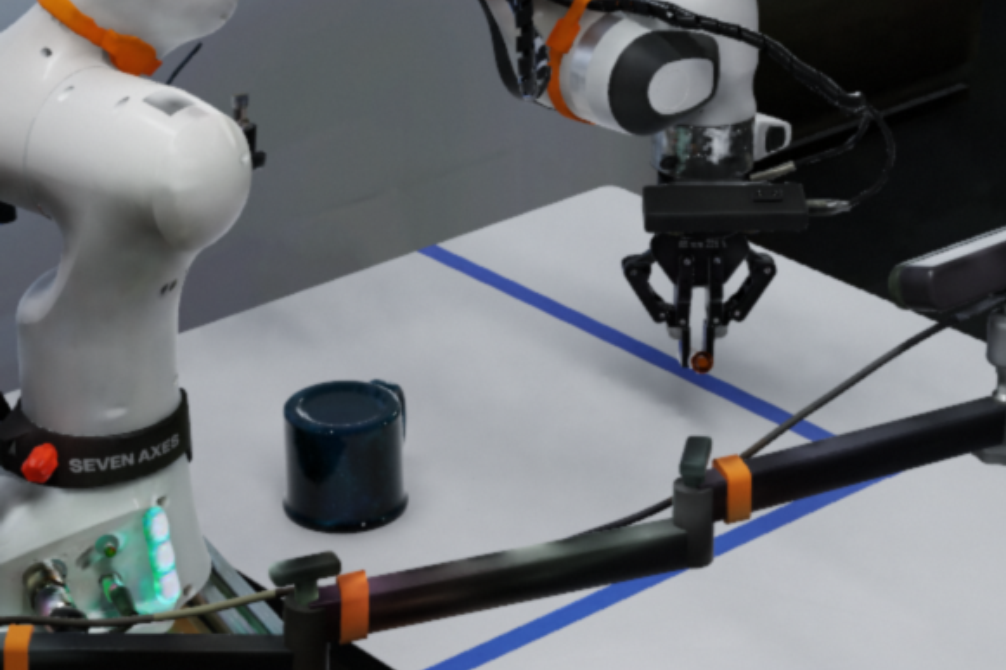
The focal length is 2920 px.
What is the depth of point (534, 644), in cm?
222.2
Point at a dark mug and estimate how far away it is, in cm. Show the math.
Position in the image: (331, 440)
Endpoints: (345, 380), (345, 532)
Span in pixels = 532 − 380 = 152 px
Actual span ≈ 13.0 cm
Distance from the camera = focal length × actual span ÷ span in pixels = 2920 × 13.0 ÷ 152 = 249.7 cm
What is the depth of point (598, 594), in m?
2.29
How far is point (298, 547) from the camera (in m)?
2.35
